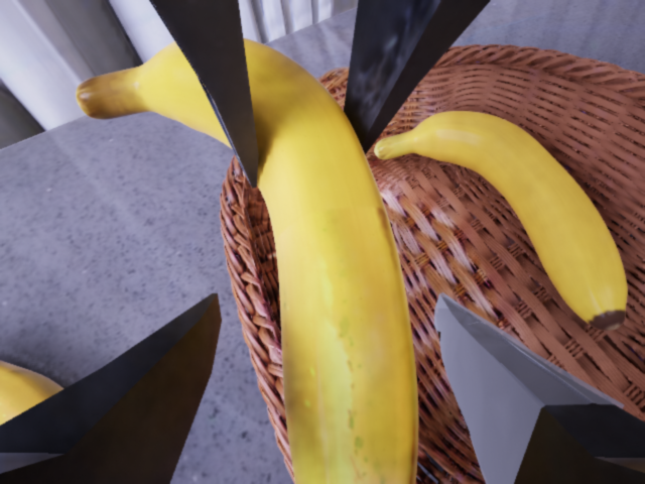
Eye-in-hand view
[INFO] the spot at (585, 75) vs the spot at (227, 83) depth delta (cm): 16.2
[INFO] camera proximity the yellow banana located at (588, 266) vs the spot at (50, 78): yellow banana located at (588, 266)
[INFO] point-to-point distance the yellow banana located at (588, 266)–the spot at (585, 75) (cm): 14.9
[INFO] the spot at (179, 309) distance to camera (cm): 26.4
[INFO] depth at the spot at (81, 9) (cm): 44.6
